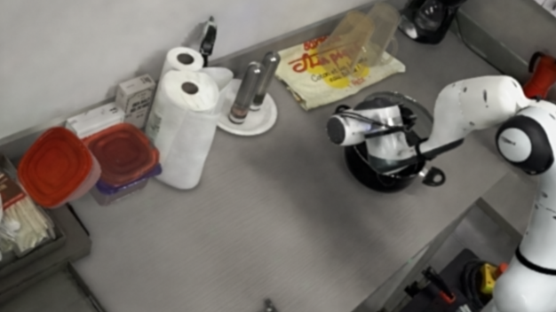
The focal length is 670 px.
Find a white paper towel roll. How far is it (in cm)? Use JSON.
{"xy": [189, 132], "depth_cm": 158.4}
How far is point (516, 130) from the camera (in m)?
1.271
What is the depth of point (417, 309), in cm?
169.6
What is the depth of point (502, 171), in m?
2.224
